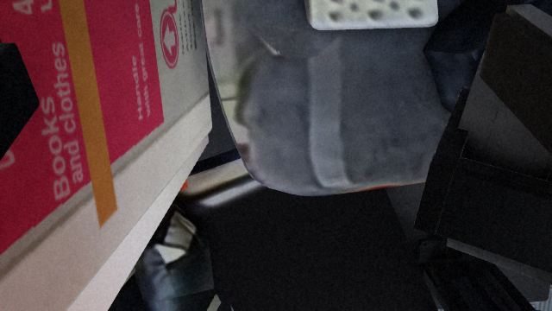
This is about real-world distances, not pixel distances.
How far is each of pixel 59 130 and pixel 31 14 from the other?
0.052m

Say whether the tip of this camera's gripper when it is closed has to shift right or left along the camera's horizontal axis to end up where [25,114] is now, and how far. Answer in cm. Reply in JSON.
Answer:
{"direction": "left", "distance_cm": 4.0}

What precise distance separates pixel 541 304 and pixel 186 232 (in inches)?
54.63

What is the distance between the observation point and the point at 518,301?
911 mm

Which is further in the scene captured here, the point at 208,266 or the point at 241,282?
the point at 241,282

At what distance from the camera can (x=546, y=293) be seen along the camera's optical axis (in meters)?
1.143

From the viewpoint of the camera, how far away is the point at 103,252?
0.252m

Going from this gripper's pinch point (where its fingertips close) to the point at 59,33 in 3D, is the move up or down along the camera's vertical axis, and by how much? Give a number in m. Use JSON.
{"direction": "up", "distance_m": 0.039}

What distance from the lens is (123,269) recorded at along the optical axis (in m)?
0.281

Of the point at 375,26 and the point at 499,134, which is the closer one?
the point at 499,134

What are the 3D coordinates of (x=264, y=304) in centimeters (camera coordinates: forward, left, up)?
(99.4, 2.5, -32.5)

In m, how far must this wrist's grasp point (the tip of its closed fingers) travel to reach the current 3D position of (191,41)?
0.372

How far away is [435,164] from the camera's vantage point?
5.03 inches

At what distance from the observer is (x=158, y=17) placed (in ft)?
1.130

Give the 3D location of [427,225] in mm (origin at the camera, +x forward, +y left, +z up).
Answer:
(139, -46, -21)

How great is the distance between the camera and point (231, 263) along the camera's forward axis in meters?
0.958

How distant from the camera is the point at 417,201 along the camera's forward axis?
1.053 meters

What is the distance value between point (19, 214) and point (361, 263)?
85.9 centimetres

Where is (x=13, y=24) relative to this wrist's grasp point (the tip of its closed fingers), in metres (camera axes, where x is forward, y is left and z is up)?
(0.097, 0.101, 0.034)

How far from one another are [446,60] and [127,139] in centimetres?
29.7

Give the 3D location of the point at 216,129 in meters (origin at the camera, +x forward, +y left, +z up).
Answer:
(1.375, 0.179, 0.080)

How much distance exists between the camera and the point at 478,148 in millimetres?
139

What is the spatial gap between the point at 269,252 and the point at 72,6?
78.5 cm

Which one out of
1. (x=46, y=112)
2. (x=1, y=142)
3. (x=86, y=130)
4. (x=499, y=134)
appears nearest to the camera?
(x=1, y=142)

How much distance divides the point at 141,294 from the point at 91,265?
671 mm

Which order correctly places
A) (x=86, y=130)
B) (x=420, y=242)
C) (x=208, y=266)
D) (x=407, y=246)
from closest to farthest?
1. (x=86, y=130)
2. (x=208, y=266)
3. (x=407, y=246)
4. (x=420, y=242)

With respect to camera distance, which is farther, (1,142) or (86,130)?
(86,130)
